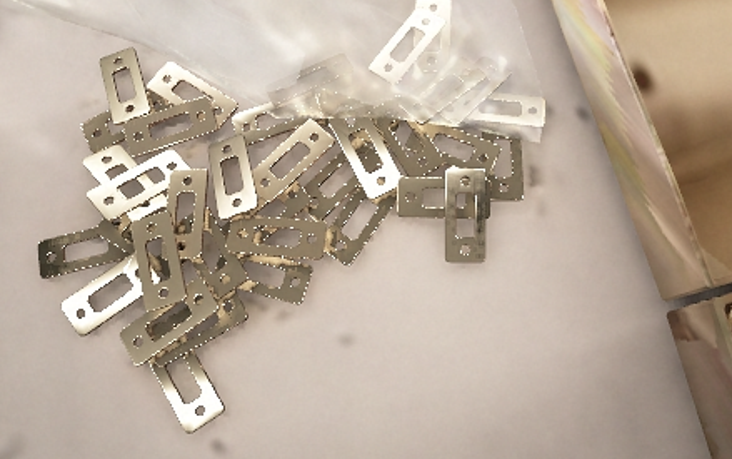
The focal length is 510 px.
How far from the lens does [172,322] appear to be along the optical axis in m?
0.201

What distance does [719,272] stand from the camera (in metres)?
0.179

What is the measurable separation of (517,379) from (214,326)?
116mm

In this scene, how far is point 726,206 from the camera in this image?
0.186 m

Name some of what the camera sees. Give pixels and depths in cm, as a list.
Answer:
- slotted metal plate (222, 207): 20.6 cm

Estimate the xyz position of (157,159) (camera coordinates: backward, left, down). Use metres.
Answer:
(-0.223, 0.085, -0.028)

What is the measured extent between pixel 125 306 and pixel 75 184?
6.1 centimetres

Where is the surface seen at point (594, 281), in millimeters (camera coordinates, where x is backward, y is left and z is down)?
(-190, -90, 20)

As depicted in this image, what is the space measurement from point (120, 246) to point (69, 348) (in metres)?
0.043

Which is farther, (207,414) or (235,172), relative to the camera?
(235,172)

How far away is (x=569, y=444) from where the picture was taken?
174 millimetres

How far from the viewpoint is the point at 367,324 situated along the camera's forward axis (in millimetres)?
196

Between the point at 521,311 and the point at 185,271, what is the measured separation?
134 millimetres

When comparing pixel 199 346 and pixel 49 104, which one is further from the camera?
pixel 49 104

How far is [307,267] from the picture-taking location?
0.668 feet

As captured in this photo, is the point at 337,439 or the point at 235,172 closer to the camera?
the point at 337,439

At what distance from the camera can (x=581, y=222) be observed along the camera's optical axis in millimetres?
197

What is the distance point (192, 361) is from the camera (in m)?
0.198
